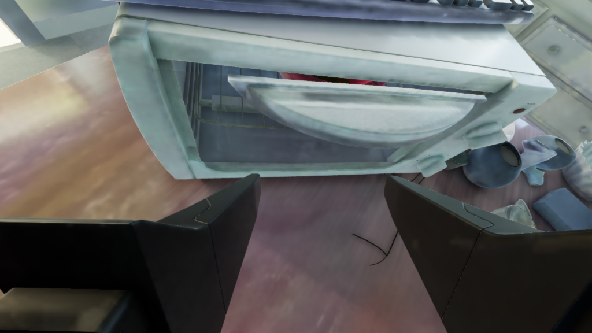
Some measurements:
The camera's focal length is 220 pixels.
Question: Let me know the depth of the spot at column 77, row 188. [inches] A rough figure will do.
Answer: 10 in

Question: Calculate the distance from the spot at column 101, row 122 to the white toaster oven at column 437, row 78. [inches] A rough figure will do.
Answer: 15 in

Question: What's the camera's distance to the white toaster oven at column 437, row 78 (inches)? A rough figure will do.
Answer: 7 in

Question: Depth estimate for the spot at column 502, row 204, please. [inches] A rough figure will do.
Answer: 16 in

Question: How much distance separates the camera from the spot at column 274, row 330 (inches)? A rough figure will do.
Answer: 9 in

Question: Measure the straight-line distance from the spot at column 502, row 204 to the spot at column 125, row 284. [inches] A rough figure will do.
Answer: 21 in

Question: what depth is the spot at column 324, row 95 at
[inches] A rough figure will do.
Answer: 6 in

